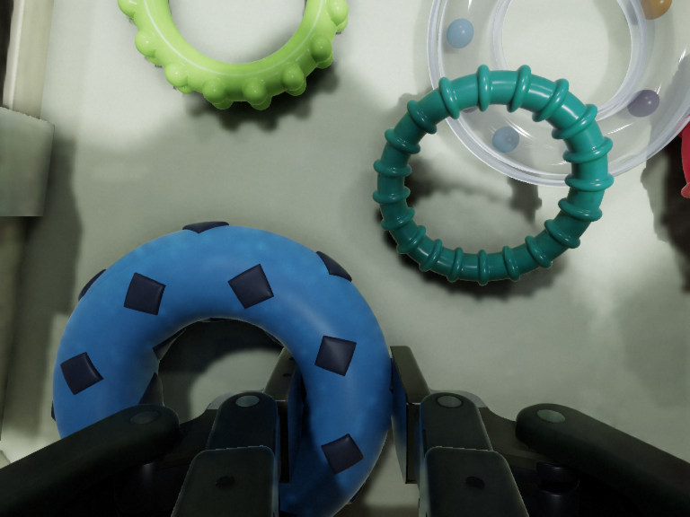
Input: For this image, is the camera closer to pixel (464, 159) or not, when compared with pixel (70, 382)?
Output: Nope
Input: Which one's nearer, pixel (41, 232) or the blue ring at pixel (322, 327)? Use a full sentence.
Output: Measured from the camera, the closer of pixel (41, 232) and the blue ring at pixel (322, 327) is the blue ring at pixel (322, 327).
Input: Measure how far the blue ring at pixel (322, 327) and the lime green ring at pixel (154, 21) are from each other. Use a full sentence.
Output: As the crow flies, the blue ring at pixel (322, 327) to the lime green ring at pixel (154, 21) is 9.8 cm.
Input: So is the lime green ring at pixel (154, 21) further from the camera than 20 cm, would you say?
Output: Nope
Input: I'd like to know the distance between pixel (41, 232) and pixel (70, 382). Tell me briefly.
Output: distance from pixel (41, 232) to pixel (70, 382) is roughly 5.7 cm
